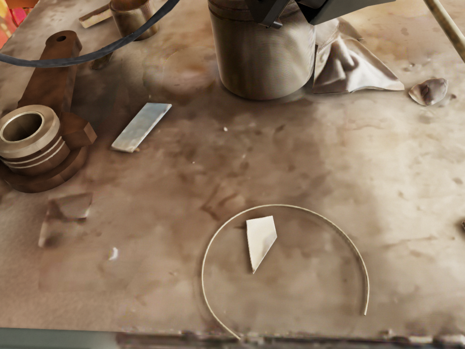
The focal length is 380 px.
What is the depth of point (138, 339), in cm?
28.8
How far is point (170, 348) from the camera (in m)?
0.282
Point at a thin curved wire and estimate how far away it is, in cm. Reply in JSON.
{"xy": [367, 296], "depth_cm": 27.9}
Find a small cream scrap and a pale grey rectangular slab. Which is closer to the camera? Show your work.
Small cream scrap: at (265, 239), depth ≈ 31.6 cm
Pale grey rectangular slab: at (132, 131), depth ≈ 41.4 cm
Comparison: 31.6 < 41.4
Answer: small cream scrap
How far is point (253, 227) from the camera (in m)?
0.324
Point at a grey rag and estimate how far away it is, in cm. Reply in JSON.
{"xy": [350, 71], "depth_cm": 40.3}
